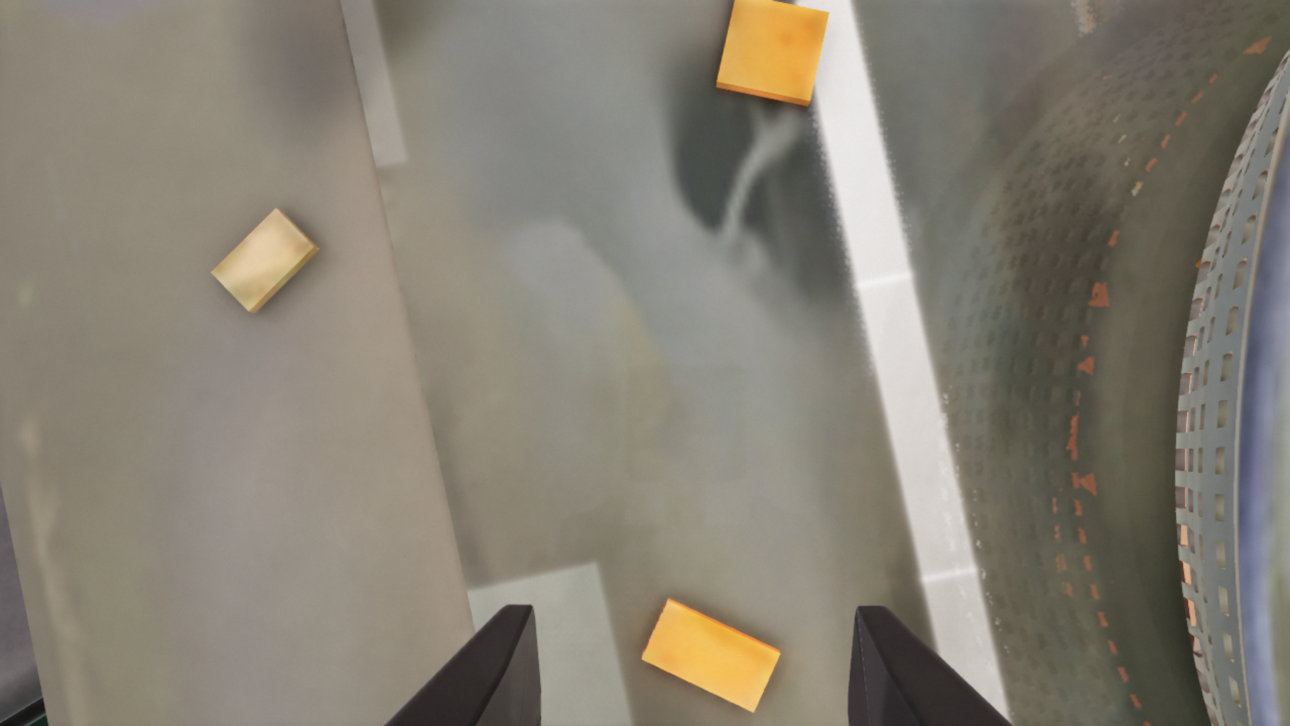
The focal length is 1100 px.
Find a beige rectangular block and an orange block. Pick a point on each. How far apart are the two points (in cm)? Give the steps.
Beige rectangular block: at (250, 271), depth ≈ 19.7 cm
Orange block: at (762, 30), depth ≈ 19.2 cm
Difference across the image ≈ 10.0 cm
Depth difference = 19.7 − 19.2 = 0.5 cm
Straight-line distance = √(difference across the image² + depth difference²) = √(10.0² + 0.5²) = 10.0 cm
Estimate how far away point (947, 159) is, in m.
0.193
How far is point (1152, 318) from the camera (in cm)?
19.0
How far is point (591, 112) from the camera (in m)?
0.196
